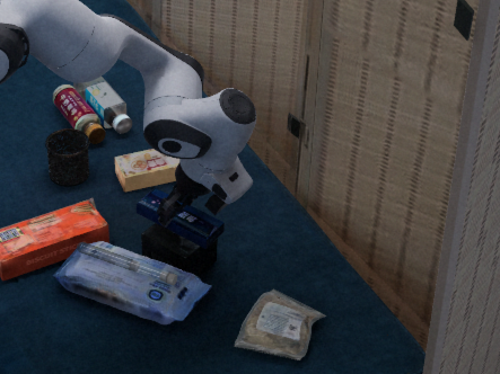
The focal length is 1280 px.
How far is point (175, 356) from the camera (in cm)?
222.4
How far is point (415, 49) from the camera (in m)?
2.299
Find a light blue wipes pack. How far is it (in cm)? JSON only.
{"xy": [152, 306], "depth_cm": 225.5}
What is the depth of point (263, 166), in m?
2.633
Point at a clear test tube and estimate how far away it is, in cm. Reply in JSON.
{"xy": [120, 259], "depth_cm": 230.7}
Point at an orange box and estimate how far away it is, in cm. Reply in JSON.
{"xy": [35, 249], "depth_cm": 237.0}
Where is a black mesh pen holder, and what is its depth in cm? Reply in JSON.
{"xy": [68, 168], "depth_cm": 255.9}
